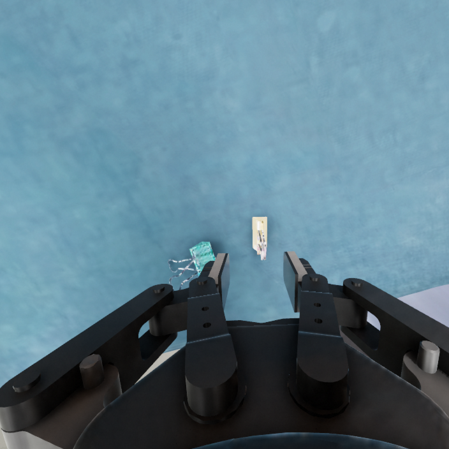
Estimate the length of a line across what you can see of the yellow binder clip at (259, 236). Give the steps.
True size ≈ 3.7 cm
Edge pixels: (259, 216), (259, 254)
Size in the image = 254 − 216 = 38 px
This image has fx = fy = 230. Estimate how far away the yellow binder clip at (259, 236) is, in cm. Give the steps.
Depth = focal length × true size / size in the image = 230 × 3.7 / 38 = 22.4 cm
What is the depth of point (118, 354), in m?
0.077
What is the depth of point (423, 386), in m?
0.065
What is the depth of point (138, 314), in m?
0.086
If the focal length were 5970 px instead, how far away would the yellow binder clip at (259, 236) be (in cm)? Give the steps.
Depth = focal length × true size / size in the image = 5970 × 3.7 / 38 = 581.3 cm
